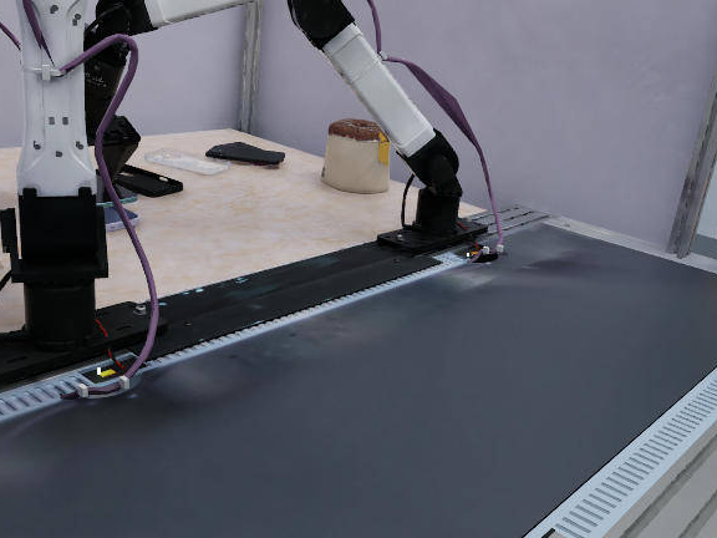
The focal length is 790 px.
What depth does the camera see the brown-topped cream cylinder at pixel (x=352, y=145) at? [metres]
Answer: Approximately 1.37 m.
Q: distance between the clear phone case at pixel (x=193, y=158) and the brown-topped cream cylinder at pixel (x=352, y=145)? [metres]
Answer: Approximately 0.33 m.
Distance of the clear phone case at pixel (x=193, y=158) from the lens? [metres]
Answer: Approximately 1.49 m.
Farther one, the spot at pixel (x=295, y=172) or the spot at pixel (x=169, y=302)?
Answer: The spot at pixel (x=295, y=172).
